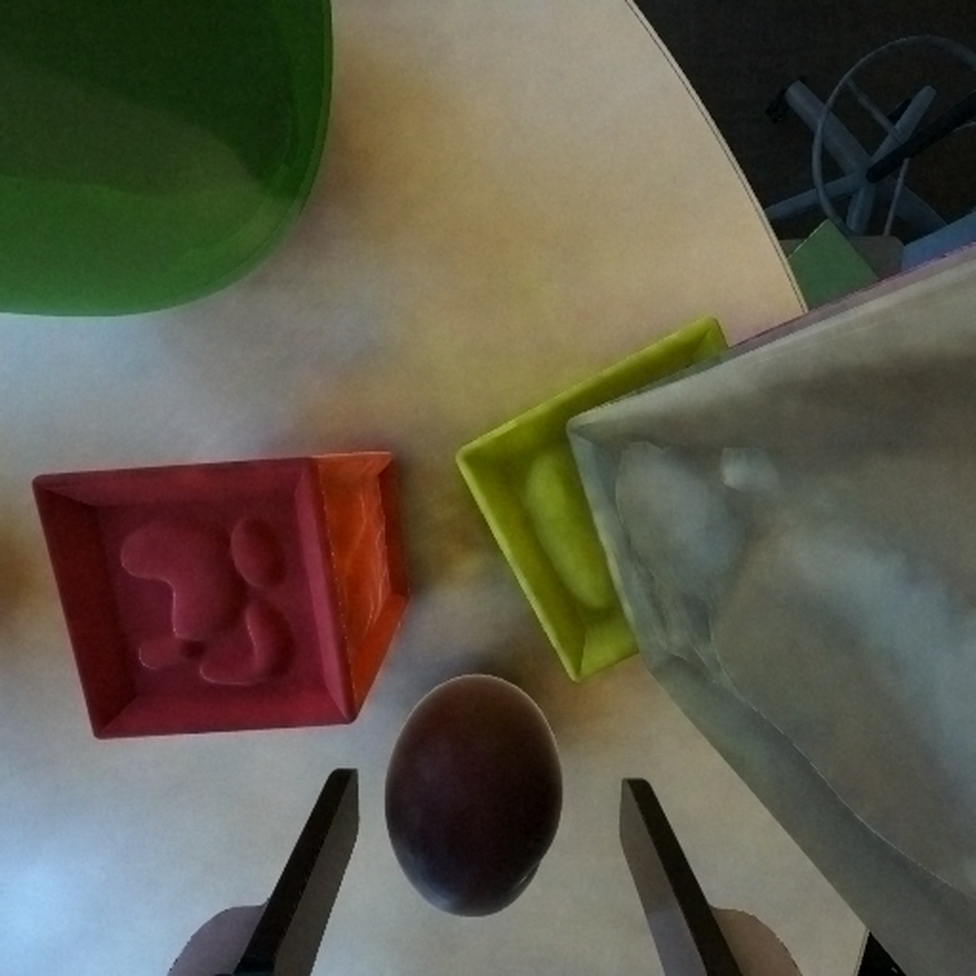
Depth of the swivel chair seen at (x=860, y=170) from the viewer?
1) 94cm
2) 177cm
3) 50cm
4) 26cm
1)
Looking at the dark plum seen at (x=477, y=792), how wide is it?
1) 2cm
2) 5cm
2)
